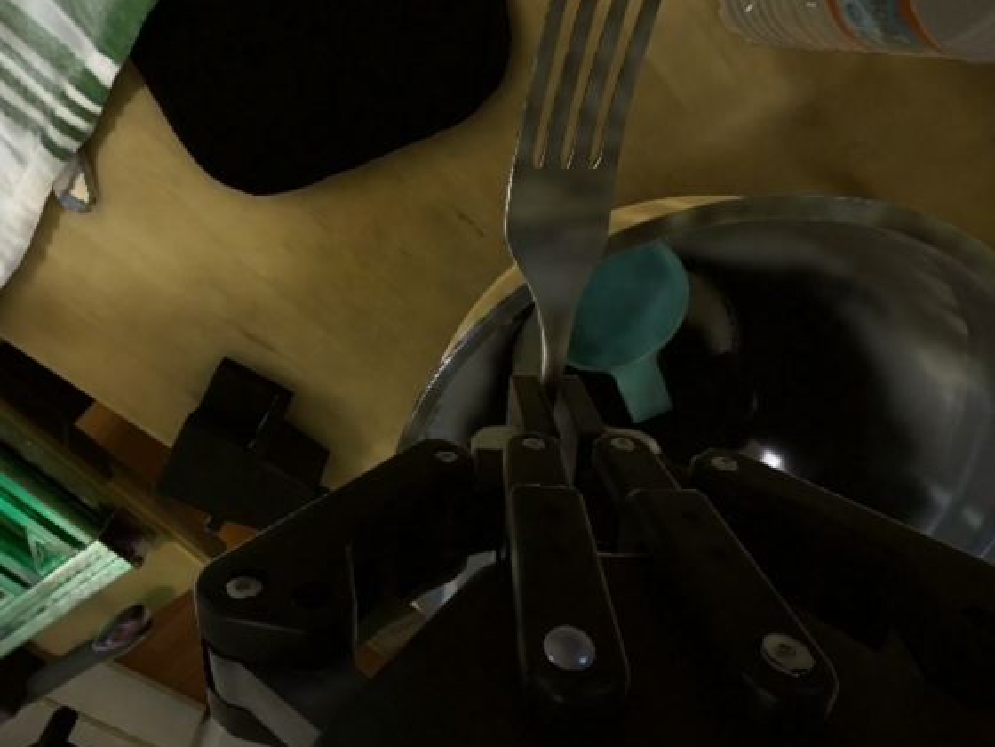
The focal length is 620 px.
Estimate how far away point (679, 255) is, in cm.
32.7
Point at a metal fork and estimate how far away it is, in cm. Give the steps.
Location: (557, 219)
Edge pixels: (510, 175), (612, 199)
Apparent size = √((612 − 510)² + (199 − 175)²) = 105 px
True size ≈ 2.6 cm
Depth = focal length × true size / apparent size = 620 × 2.6 / 105 = 15.4 cm
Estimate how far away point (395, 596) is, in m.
0.113
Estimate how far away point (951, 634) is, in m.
0.083
